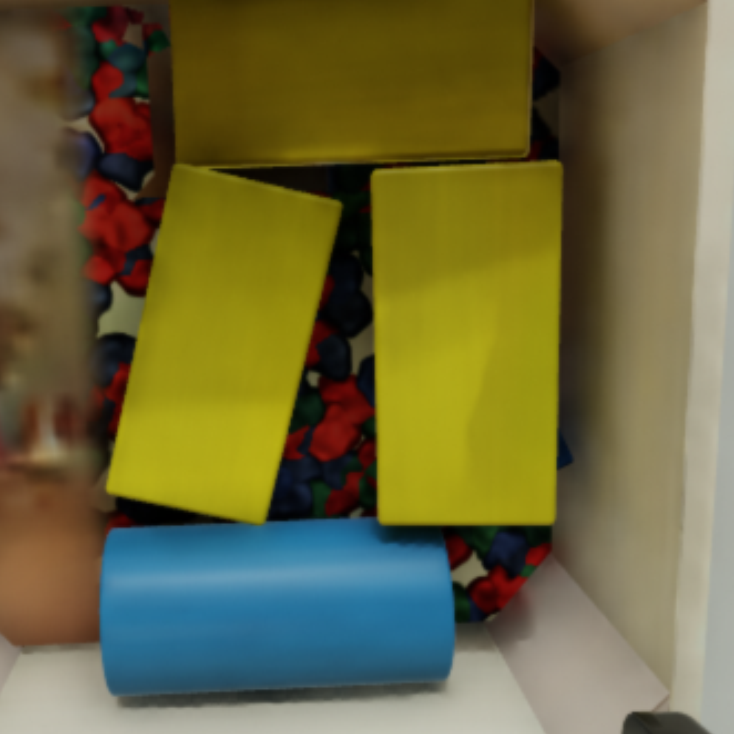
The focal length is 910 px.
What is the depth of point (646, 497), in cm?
13.8
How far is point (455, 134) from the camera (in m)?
0.14
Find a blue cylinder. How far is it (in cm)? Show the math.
Location: (342, 568)
Edges: (99, 613), (454, 596)
Size in pixels = √((454 − 99)² + (613 − 596)²) = 355 px
Physical size ≈ 6.0 cm
Depth = focal length × physical size ÷ size in pixels = 910 × 6.0 ÷ 355 = 15.4 cm
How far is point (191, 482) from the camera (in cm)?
16.3
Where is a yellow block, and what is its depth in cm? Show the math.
Location: (477, 435)
Edges: (466, 164), (466, 524)
Size in pixels = 524 − 164 = 360 px
Physical size ≈ 5.9 cm
Depth = focal length × physical size ÷ size in pixels = 910 × 5.9 ÷ 360 = 14.9 cm
